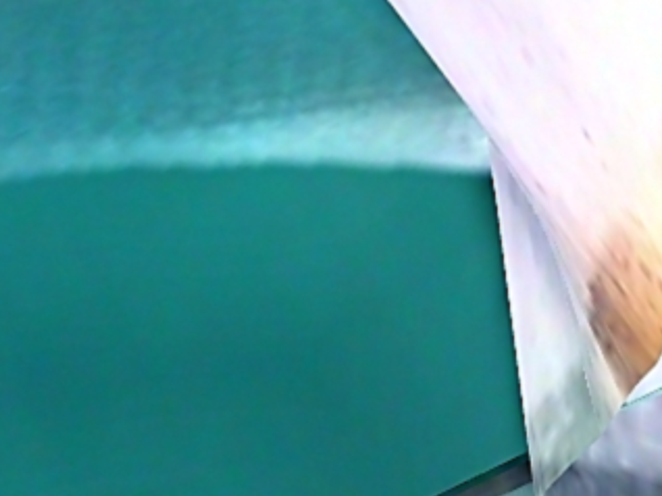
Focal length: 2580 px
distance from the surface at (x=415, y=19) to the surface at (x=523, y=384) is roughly 4.2 inches
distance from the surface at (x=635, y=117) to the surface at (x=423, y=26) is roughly 3.2 inches
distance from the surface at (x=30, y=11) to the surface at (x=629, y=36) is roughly 10.5 inches
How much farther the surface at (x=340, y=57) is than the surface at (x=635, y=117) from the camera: 8.1 inches.
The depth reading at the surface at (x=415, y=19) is 20.9 inches.
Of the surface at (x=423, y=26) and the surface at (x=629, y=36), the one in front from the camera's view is the surface at (x=629, y=36).
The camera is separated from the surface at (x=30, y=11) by 26.6 inches.
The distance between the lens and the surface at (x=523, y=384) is 23.6 inches.
